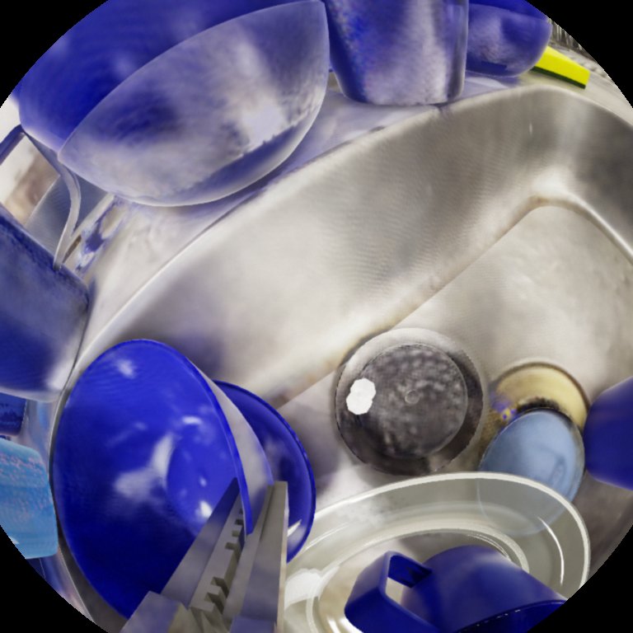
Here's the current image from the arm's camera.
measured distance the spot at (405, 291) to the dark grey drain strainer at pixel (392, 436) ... 91 millimeters
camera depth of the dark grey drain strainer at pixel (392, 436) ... 122 millimeters
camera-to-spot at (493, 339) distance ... 140 millimeters
